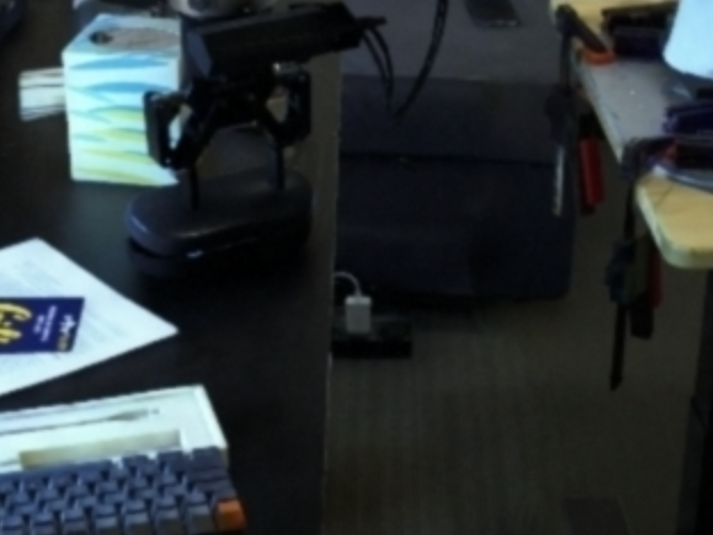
[request] So how far away from us is the spot at pixel x=334, y=520 in this picture? Use a full sentence.
[reply] Along the camera's viewing axis, the spot at pixel x=334, y=520 is 2.42 metres out.
[request] Would you say the spot at pixel x=231, y=474 is behind the spot at pixel x=23, y=181, depth-wise, from the camera's view? True or false?
[reply] False
[request] Which sits closer to the camera, the spot at pixel x=430, y=248 or the spot at pixel x=33, y=181, in this frame? Use a full sentence.
[reply] Measured from the camera, the closer of the spot at pixel x=430, y=248 and the spot at pixel x=33, y=181 is the spot at pixel x=33, y=181.
[request] Can you see whether the spot at pixel x=593, y=101 or the spot at pixel x=243, y=33 is farther from the camera? Use a full sentence.
[reply] Of the spot at pixel x=593, y=101 and the spot at pixel x=243, y=33, the camera is farther from the spot at pixel x=593, y=101.
[request] Let me check the distance from the spot at pixel x=593, y=101 to the spot at pixel x=231, y=474. Use a full sentence.
[reply] The straight-line distance between the spot at pixel x=593, y=101 and the spot at pixel x=231, y=474 is 0.75 metres.
[request] Report the point-to-point distance between the spot at pixel x=23, y=181 and the spot at pixel x=334, y=520. Use a full sentence.
[reply] The segment joining the spot at pixel x=23, y=181 and the spot at pixel x=334, y=520 has a length of 0.92 metres.
[request] How far is the spot at pixel x=430, y=248 to the spot at pixel x=33, y=181? Use a full sentence.
[reply] The segment joining the spot at pixel x=430, y=248 and the spot at pixel x=33, y=181 has a length of 1.32 metres.
